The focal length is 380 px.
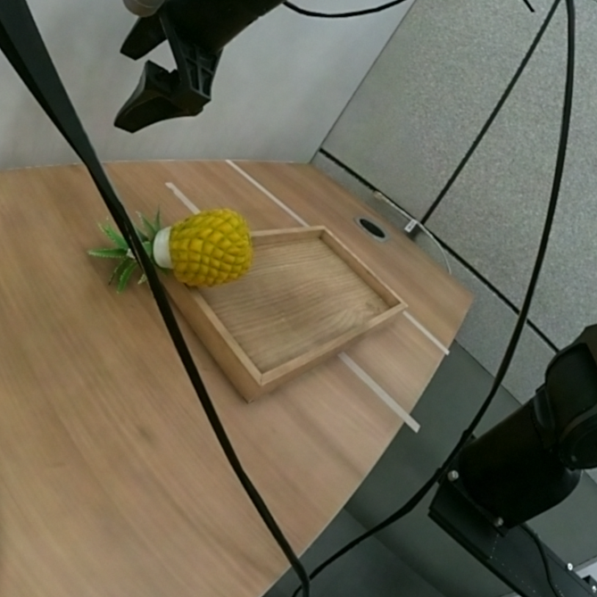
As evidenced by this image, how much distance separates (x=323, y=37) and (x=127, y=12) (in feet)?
1.10

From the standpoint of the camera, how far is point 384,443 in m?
0.30

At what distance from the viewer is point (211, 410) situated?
0.419 feet

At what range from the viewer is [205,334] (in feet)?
0.93

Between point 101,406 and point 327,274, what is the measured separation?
0.976 feet

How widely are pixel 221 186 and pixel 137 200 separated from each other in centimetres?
14.8

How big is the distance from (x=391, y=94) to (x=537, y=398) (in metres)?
0.62

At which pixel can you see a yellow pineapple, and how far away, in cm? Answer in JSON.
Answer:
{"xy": [197, 252], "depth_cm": 25.8}

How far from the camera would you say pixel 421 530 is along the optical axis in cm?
90.3

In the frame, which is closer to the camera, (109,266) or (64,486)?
(64,486)

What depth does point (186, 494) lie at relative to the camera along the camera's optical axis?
0.20 metres

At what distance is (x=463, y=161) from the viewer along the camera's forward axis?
24.78 inches

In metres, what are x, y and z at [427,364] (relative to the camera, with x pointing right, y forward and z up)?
(0.153, 0.426, -0.080)

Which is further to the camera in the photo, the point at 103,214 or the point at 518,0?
the point at 518,0

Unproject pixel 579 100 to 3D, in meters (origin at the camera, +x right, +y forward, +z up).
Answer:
(0.504, 0.466, 0.325)

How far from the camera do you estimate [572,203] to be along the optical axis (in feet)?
1.75

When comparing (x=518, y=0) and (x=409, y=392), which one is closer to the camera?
(x=409, y=392)

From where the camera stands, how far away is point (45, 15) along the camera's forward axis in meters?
0.21
